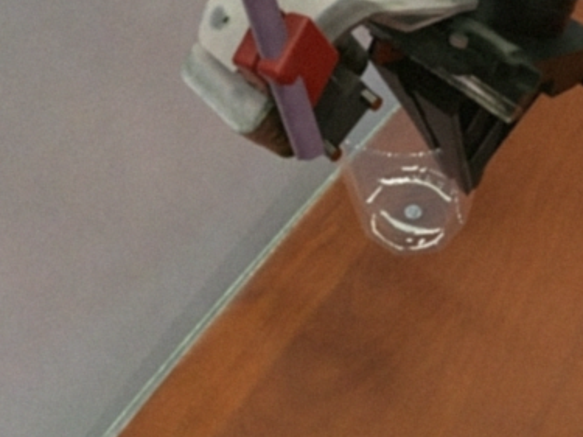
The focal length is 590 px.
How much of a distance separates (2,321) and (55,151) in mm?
87

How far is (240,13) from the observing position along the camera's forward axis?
0.15 m

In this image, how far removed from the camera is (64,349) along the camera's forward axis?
0.30 m

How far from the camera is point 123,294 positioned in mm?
329

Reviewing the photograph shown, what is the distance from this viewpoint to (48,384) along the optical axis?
11.95 inches

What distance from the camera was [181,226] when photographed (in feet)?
1.14

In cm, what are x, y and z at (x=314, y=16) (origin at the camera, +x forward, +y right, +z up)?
(13.8, 0.5, 4.9)

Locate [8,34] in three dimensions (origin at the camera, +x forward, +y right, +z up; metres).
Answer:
(0.212, -0.116, 0.074)

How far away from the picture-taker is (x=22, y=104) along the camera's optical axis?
0.760ft

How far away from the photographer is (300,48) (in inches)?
4.62

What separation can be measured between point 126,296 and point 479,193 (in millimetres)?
224

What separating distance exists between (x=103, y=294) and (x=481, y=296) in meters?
0.21

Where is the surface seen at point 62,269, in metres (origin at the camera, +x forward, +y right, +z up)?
(0.285, -0.118, -0.025)

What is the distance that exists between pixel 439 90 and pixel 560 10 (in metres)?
0.05

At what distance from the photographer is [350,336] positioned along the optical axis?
30.7 centimetres

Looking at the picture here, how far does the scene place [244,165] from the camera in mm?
375
